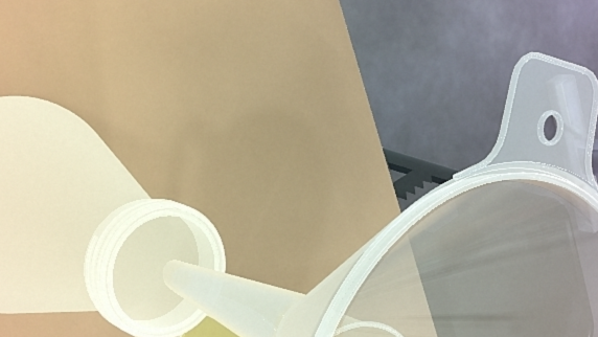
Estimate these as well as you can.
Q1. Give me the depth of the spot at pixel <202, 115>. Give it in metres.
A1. About 0.469 m.

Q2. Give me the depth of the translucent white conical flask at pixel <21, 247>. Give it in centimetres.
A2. About 30.6 cm.

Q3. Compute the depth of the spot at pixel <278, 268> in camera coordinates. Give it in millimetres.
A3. About 511 mm.

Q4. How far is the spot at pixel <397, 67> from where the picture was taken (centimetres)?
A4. About 173.5 cm.

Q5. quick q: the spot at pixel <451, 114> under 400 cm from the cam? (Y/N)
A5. Y.

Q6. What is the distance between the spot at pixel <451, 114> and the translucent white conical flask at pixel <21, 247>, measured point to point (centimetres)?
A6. About 159.7 cm.

